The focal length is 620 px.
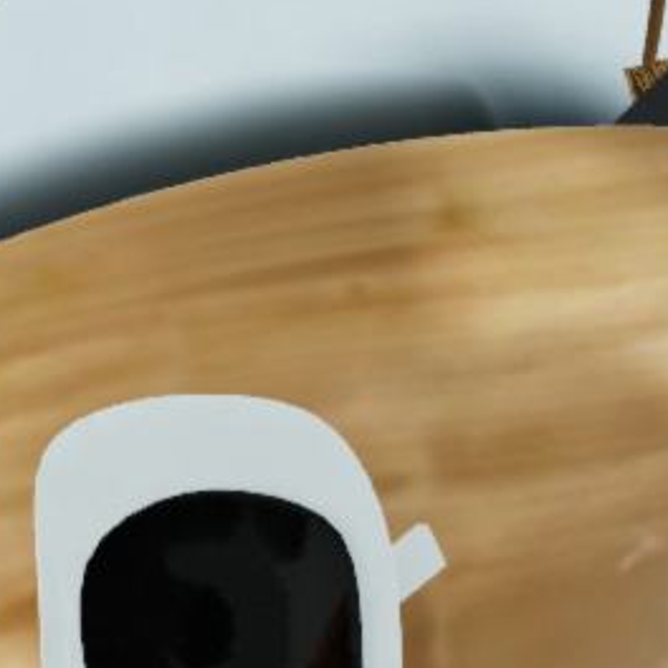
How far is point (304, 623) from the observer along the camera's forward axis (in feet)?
0.24

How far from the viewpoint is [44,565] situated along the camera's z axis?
0.194 feet

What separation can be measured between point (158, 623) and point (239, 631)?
0.01 m

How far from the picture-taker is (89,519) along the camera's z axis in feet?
0.21

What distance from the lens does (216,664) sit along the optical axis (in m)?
0.07

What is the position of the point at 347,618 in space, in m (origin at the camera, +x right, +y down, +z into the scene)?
(0.003, 0.037, 0.077)

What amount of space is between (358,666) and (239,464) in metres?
0.03

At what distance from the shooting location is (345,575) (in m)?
0.08

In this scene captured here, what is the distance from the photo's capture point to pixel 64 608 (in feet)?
0.19

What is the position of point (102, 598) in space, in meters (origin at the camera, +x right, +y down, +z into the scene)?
(-0.026, 0.030, 0.062)

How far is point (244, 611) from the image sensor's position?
6.9 cm

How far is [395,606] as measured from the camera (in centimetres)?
7.9

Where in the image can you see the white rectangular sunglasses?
(292, 585)

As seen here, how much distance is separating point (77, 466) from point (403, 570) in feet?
0.19
